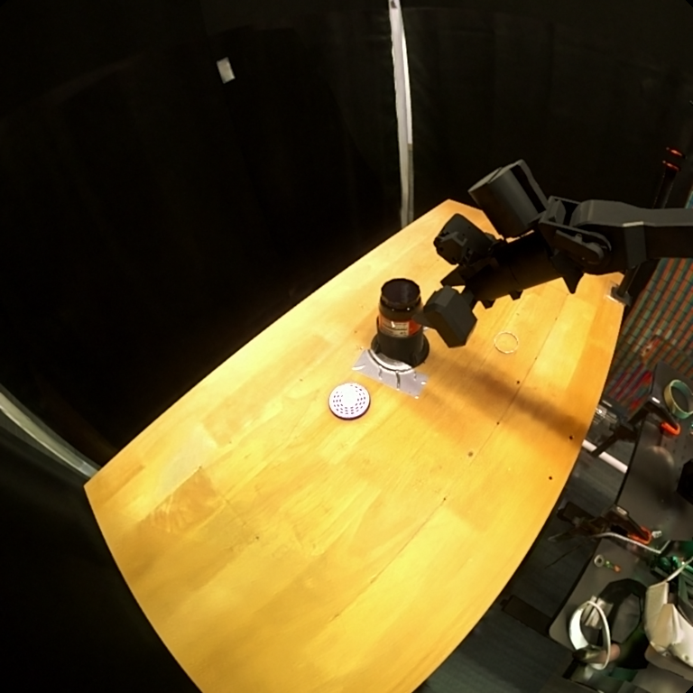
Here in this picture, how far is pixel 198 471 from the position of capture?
0.47 m

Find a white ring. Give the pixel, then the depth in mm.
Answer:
(573, 632), 252 mm

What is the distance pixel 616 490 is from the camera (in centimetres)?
103.3

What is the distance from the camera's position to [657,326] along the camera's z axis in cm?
80.3

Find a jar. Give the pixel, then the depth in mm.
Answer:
(391, 309), 484 mm

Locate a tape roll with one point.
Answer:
(668, 394)

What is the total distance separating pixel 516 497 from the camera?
391mm

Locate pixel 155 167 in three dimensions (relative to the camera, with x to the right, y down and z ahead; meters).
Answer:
(-0.362, -0.340, 0.499)

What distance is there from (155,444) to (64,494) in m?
0.26

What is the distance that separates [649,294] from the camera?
77.9 cm

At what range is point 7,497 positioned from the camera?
0.26 metres

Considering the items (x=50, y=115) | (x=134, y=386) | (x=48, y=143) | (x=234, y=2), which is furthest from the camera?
(x=134, y=386)

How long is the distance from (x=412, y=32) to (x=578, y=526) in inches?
50.09

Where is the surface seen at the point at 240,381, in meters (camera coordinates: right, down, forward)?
(-0.190, 0.062, 0.577)

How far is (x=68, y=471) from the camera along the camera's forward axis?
55.7cm

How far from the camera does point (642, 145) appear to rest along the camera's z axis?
1.477ft

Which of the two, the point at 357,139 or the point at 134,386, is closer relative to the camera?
the point at 134,386

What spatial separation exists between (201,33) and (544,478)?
3.124 feet

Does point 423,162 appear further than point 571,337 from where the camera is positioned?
Yes

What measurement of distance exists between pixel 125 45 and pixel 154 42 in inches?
2.15
